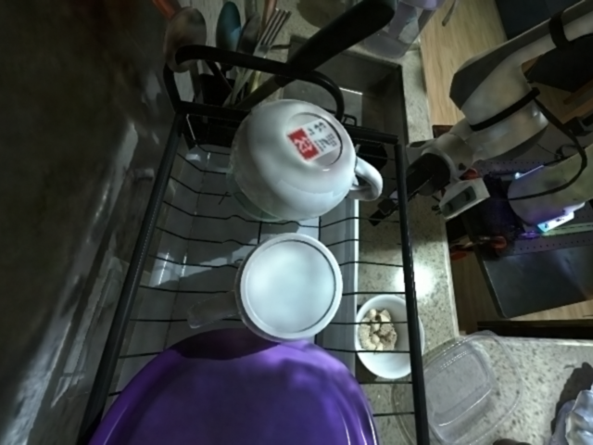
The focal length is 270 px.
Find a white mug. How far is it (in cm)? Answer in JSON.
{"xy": [304, 151], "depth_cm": 20.6}
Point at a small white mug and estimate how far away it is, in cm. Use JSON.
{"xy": [265, 295], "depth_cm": 17.7}
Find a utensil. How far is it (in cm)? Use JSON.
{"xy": [253, 22], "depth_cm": 22.0}
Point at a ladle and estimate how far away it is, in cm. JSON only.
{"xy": [186, 21], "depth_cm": 20.7}
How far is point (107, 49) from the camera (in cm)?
22.0
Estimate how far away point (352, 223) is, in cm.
32.7
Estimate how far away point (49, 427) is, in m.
0.213
